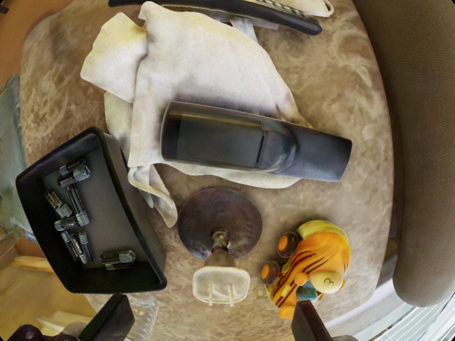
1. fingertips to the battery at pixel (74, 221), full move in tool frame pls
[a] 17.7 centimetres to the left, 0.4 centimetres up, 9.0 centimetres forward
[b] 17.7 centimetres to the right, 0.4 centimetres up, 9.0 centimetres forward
[a] 17.7 centimetres to the left, 0.4 centimetres up, 9.0 centimetres forward
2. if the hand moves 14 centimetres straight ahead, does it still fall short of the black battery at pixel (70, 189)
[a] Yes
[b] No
[b] No
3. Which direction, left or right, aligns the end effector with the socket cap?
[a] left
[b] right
[b] right
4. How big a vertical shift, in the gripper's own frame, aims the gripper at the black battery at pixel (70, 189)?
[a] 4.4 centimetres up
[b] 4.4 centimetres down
[a] 4.4 centimetres up
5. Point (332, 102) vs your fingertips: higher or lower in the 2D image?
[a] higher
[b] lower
[a] higher
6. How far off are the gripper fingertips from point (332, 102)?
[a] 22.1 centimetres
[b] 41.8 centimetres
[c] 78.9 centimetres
[a] 22.1 centimetres
